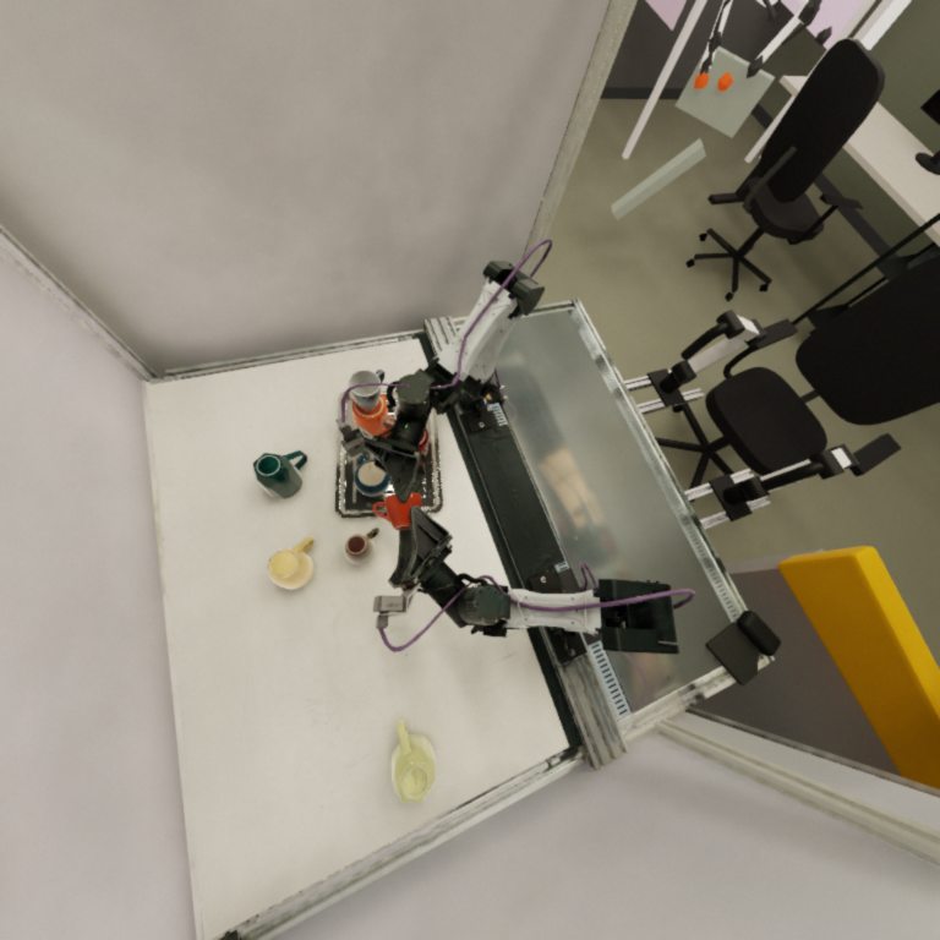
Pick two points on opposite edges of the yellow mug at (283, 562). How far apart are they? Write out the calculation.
Real size: about 8.6 cm
Edges: (268, 562), (312, 562)
Size in pixels = 312 - 268 = 44 px
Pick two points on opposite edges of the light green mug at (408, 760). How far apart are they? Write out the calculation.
Real size: about 8.3 cm
Edges: (391, 760), (435, 760)
Size in pixels = 435 - 391 = 44 px
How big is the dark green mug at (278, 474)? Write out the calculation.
Real size: about 10.2 cm
Edges: (254, 474), (300, 474)
Size in pixels = 300 - 254 = 46 px
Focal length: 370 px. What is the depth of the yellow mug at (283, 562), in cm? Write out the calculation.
Distance = focal length * real size / size in pixels = 370 * 8.6 / 44 = 72.3 cm
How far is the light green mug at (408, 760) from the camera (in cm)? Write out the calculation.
Distance = focal length * real size / size in pixels = 370 * 8.3 / 44 = 69.8 cm
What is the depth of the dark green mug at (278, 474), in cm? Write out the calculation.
Distance = focal length * real size / size in pixels = 370 * 10.2 / 46 = 82.0 cm
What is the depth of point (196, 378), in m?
0.94
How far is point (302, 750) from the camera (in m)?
0.71
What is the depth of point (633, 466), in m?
1.07
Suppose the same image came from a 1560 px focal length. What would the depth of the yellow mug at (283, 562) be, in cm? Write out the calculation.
Distance = focal length * real size / size in pixels = 1560 * 8.6 / 44 = 304.9 cm
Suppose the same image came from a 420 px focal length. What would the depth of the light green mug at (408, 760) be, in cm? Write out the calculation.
Distance = focal length * real size / size in pixels = 420 * 8.3 / 44 = 79.2 cm
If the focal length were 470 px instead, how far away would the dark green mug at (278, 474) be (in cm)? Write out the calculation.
Distance = focal length * real size / size in pixels = 470 * 10.2 / 46 = 104.2 cm
